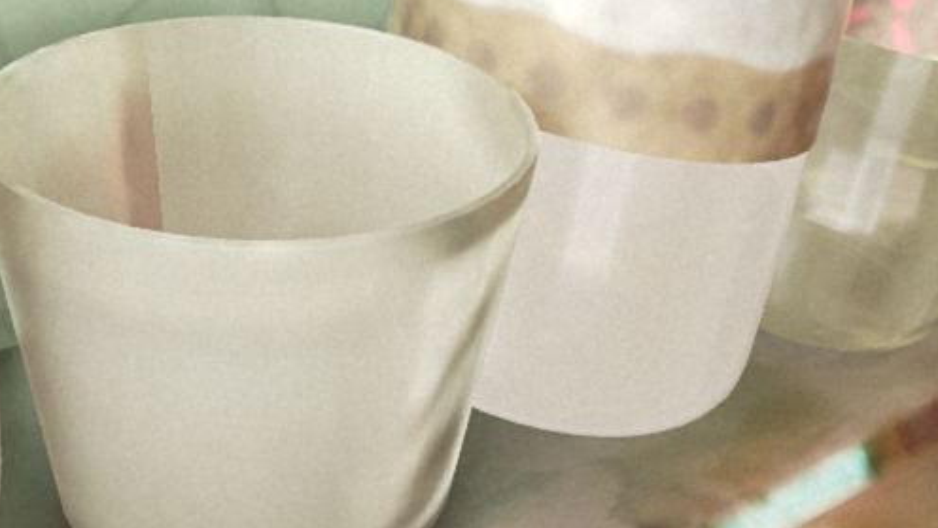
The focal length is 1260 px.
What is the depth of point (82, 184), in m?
0.199
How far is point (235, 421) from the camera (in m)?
0.159
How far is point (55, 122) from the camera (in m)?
0.192
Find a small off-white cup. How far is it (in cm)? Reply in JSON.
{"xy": [154, 212], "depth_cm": 21.3}
